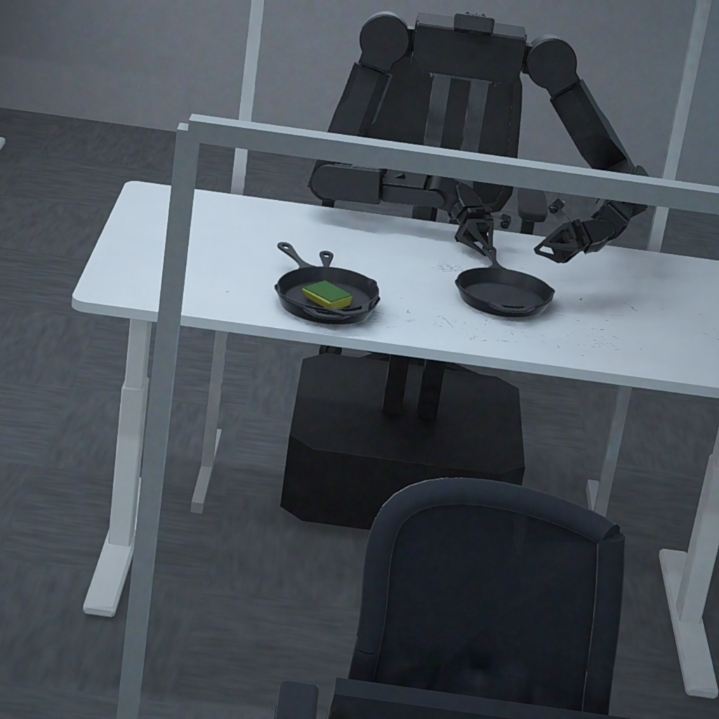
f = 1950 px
Query: Distance of the black cast iron frying pan located at [502, 291] from the lens in centimetres?
Result: approximately 446 cm
Query: I need to know which is nearer the camera, the yellow green sponge located at [335, 294] or the point at [580, 522].
Result: the point at [580, 522]
Query: Find the depth of the point at [435, 385]. (Unit: centimetres)
Result: approximately 509 cm
Query: how far away is the point at [506, 663] from the camera in this shot
(Unit: centimetres)
Result: approximately 304 cm
Query: Find which of the point at [430, 107] and the point at [509, 623] lies farther from the camera.
Result: the point at [430, 107]
